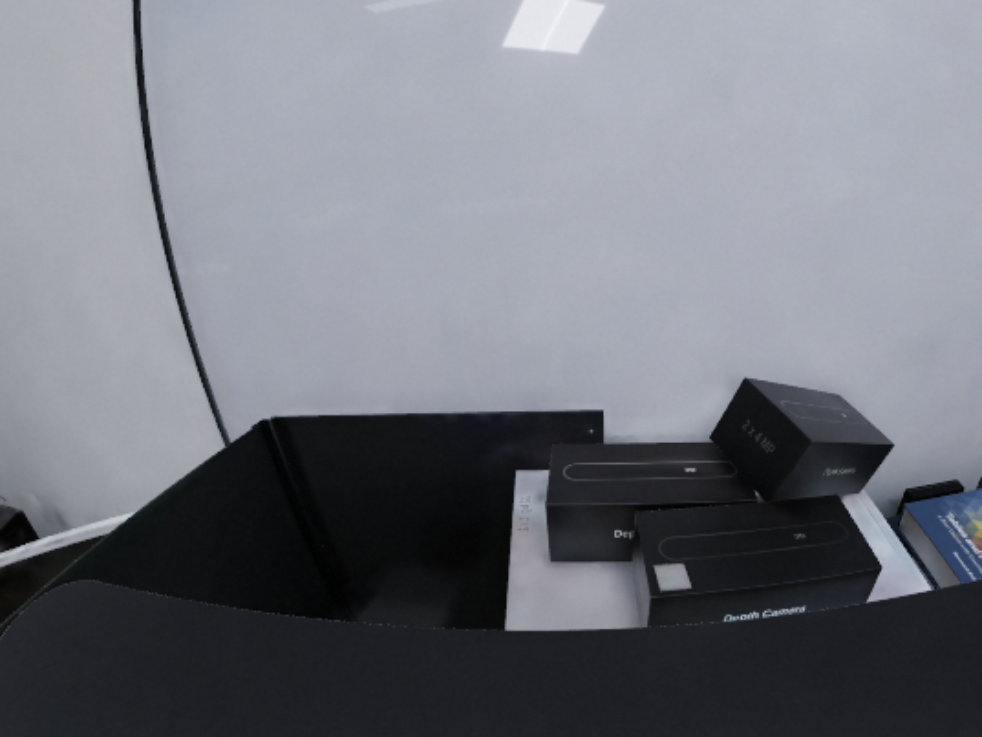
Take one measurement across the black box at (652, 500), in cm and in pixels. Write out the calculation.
True span ≈ 19.5 cm
Endpoints: (545, 504), (756, 498)
Span in the image = sqrt((756 - 545)^2 + (504 - 498)^2) = 211 px
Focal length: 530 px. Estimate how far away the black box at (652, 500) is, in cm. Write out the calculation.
Distance from the camera = focal length * true span / span in the image = 530 * 19.5 / 211 = 49.0 cm
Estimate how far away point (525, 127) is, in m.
0.481
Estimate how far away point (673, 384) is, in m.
0.615
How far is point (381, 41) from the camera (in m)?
0.438
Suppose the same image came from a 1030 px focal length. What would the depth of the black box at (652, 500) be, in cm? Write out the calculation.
Distance from the camera = focal length * true span / span in the image = 1030 * 19.5 / 211 = 95.2 cm
